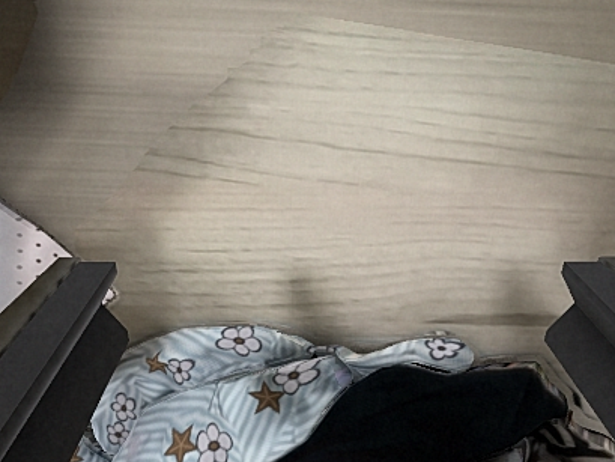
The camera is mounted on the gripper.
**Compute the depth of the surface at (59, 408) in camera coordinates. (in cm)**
About 8.3 centimetres.

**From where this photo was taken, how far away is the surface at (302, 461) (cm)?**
About 23.9 centimetres.

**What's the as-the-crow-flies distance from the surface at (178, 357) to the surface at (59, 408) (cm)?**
About 18.0 centimetres.

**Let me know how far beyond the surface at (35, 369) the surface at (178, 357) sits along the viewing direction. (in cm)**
About 18.5 centimetres.

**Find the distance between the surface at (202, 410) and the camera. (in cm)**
About 24.8 centimetres.

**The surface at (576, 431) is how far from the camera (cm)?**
About 27.7 centimetres.

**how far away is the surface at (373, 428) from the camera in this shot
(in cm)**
About 24.8 centimetres.

